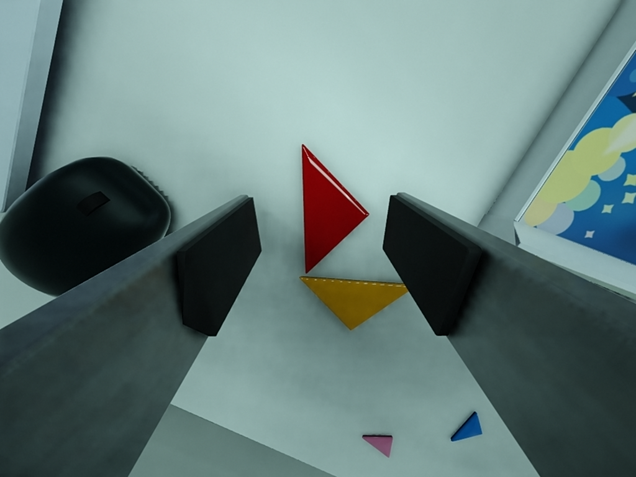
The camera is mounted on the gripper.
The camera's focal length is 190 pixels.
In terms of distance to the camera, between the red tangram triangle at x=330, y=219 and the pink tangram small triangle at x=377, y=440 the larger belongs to the pink tangram small triangle.
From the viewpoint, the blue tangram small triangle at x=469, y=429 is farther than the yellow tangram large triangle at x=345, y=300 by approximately 37 mm.
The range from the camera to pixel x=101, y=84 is 106 mm.
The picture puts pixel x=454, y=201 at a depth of 123 mm.
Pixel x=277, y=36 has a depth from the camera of 100 mm.
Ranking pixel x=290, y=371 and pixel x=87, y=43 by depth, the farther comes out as pixel x=290, y=371.
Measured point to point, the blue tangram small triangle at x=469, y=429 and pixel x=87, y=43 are 384 mm apart.
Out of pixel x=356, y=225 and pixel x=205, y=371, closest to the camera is pixel x=356, y=225.
